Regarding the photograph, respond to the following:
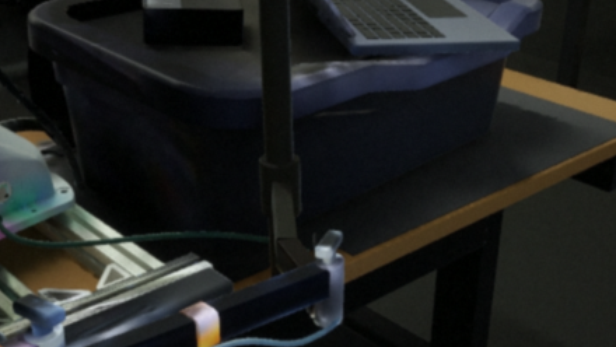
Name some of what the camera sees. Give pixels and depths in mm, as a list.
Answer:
- laptop (437,28): 1153 mm
- small dark box (203,7): 1060 mm

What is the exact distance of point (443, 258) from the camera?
5.180ft

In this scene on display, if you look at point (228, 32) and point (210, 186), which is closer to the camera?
point (210, 186)

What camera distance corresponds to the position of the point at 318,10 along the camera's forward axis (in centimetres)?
119.8

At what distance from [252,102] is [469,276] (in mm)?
936

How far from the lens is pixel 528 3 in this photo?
50.13 inches

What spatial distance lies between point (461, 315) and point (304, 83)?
37.67 inches

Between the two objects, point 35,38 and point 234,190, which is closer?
point 234,190

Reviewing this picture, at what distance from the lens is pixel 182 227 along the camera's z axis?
104.9 cm

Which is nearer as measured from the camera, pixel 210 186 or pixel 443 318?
pixel 210 186

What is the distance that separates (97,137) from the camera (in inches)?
43.42

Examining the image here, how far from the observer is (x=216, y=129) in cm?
94.0

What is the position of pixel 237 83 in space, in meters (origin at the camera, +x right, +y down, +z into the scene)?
(-0.072, -0.092, 0.916)

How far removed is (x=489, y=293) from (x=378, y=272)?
381 mm

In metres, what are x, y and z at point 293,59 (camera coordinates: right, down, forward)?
(-0.017, -0.134, 1.056)

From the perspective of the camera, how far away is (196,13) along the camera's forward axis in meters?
1.055

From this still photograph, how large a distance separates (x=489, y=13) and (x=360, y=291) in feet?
1.593

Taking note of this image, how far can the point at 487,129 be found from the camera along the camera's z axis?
137.6 centimetres
